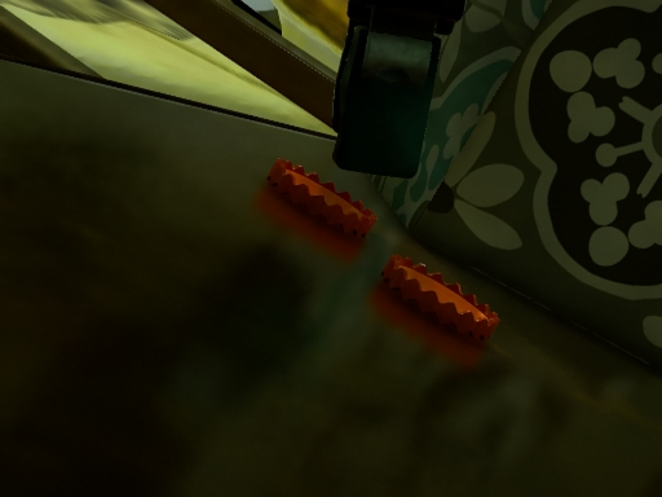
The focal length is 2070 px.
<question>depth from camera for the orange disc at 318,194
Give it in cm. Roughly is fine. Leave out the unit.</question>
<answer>55</answer>
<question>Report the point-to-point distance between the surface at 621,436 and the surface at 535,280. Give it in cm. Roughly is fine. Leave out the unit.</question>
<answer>12</answer>
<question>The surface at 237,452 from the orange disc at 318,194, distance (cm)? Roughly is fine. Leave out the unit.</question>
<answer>24</answer>
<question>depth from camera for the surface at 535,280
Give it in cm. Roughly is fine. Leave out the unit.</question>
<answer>63</answer>
